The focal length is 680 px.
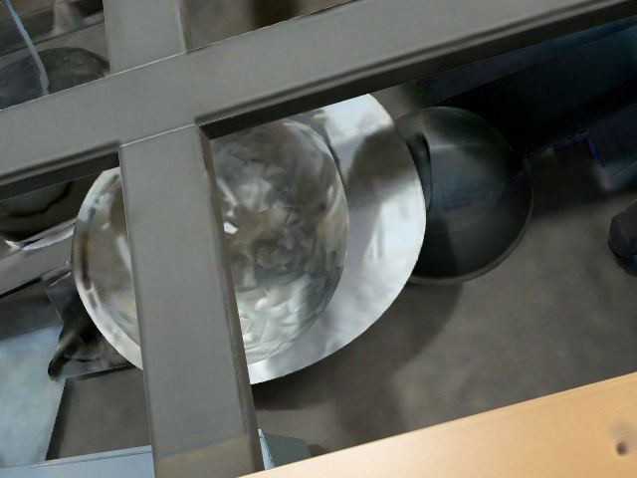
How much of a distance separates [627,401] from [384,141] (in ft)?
0.94

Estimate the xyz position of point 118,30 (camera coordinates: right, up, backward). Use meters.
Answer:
(-0.121, 0.126, -0.409)

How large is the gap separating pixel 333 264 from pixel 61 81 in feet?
1.14

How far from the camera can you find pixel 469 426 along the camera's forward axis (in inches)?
10.86

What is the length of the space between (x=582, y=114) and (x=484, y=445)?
40.8 centimetres

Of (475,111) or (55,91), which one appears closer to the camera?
(475,111)

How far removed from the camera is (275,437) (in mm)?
480

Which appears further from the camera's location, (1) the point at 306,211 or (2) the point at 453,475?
(1) the point at 306,211

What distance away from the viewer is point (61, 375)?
63.9cm

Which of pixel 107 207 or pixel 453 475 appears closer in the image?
pixel 453 475

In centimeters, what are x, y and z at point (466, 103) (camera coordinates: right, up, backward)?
(13.1, 12.1, -60.0)

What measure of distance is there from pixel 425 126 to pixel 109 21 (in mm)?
270

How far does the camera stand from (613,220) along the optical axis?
0.53m

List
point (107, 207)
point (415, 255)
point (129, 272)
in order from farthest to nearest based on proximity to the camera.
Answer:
1. point (129, 272)
2. point (107, 207)
3. point (415, 255)

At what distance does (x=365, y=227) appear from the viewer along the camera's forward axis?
50.3 cm

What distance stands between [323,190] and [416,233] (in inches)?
5.49

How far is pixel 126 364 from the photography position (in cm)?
63.6

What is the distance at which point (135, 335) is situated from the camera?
53.7 centimetres

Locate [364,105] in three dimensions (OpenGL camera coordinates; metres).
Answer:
(0.035, 0.102, -0.513)

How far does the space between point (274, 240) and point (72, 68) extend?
0.932ft

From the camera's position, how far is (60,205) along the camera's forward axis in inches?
26.82

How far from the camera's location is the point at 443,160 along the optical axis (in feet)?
1.80

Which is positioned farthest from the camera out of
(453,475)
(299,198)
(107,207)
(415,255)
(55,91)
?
(55,91)
